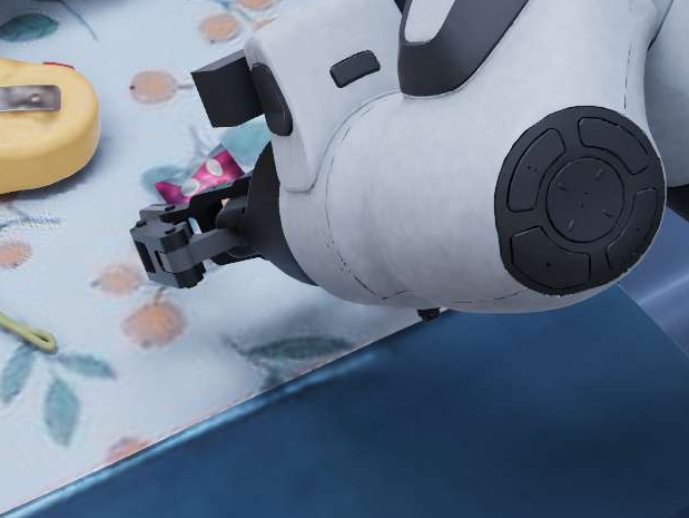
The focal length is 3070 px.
Between the spot at <424, 16> and the yellow tape measure seen at <48, 100>, the one more in the foreground is the spot at <424, 16>.
The distance separating the yellow tape measure seen at <48, 100> and the spot at <537, 246> is roughly 41 cm.
In this photo, of the spot at <537, 246> and the spot at <299, 510>, the more distant one is the spot at <299, 510>.
